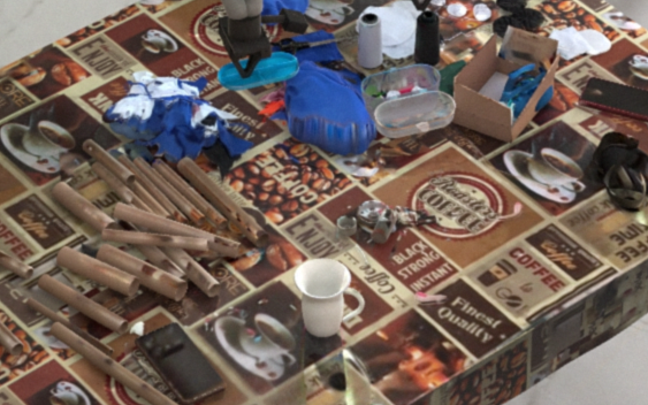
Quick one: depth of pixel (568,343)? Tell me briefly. Estimated at 4.5 m.
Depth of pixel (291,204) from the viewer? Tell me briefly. About 4.6 m from the camera.
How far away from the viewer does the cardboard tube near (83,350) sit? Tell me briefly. About 4.3 m from the camera.
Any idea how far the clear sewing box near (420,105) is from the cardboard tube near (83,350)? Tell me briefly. Straight line: 0.8 m.
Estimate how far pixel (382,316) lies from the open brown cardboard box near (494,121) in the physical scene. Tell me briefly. Just about 0.5 m.
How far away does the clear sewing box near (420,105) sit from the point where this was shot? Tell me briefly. The camera is 4.8 m from the clear sewing box near (420,105).
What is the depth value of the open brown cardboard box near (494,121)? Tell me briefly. About 4.7 m.
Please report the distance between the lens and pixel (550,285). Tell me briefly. The depth is 4.5 m.
